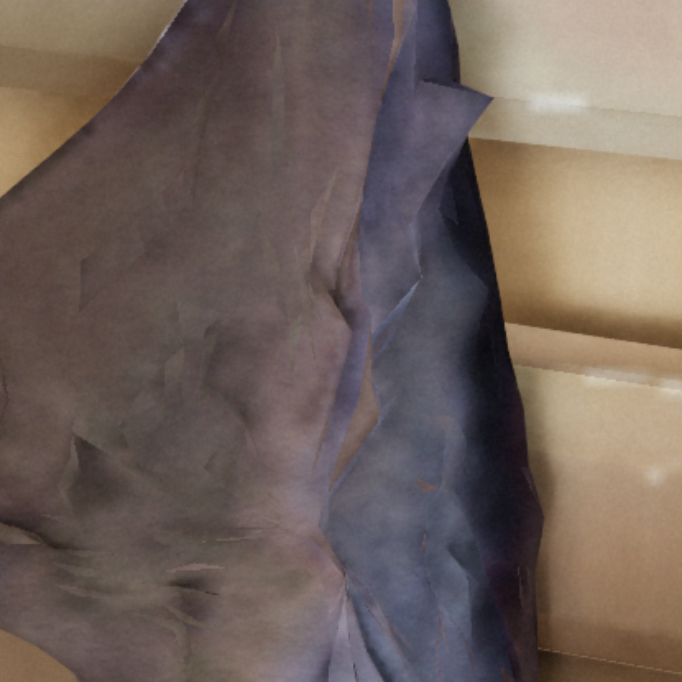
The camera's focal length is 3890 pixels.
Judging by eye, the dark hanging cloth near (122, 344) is 55.8 cm from the camera.
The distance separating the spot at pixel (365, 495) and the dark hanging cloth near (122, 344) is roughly 5.1 cm.
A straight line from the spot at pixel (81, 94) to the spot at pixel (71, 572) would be 9.1 cm long.
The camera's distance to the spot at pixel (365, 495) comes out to 58.7 cm.
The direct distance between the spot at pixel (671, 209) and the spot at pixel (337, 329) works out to 8.1 cm.
